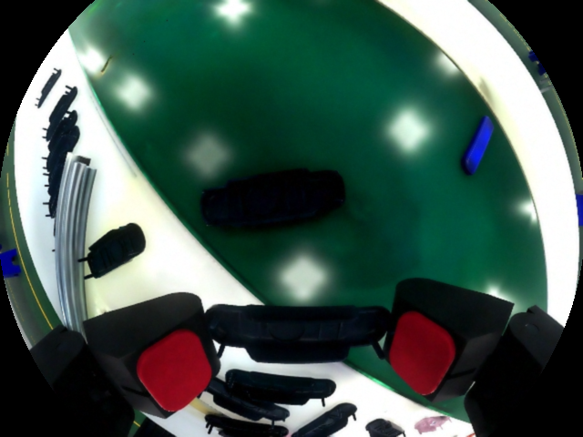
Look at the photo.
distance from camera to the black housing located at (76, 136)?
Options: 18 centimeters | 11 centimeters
11 centimeters
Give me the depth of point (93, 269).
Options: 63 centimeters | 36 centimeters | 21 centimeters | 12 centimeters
12 centimeters
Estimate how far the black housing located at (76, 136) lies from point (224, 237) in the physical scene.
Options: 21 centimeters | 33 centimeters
21 centimeters
